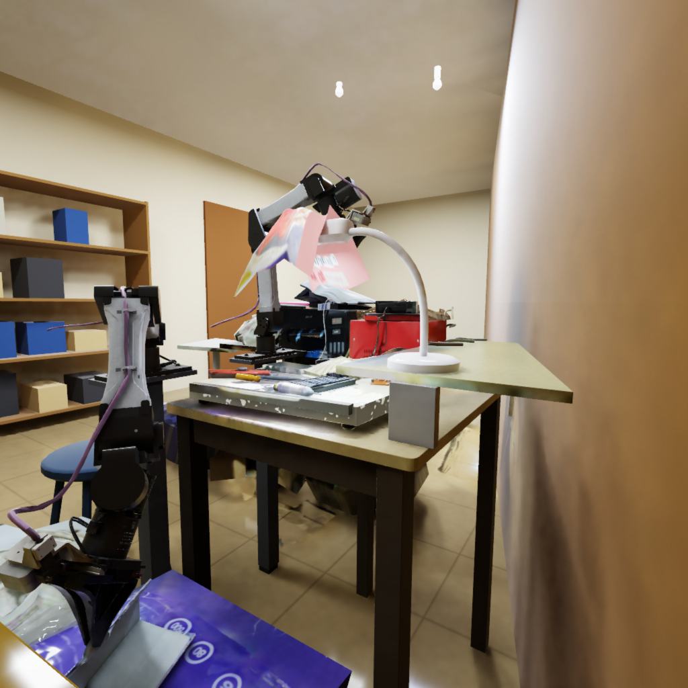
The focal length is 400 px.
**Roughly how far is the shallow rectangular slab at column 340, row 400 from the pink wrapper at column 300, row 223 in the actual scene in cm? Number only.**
28.5

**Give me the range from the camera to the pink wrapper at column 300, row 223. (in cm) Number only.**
61.4

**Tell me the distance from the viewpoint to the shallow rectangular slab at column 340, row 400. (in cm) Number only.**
64.1

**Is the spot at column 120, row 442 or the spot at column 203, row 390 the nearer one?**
spot at column 120, row 442

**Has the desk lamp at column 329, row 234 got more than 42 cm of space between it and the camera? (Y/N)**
Y

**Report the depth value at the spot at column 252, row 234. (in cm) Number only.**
125.9

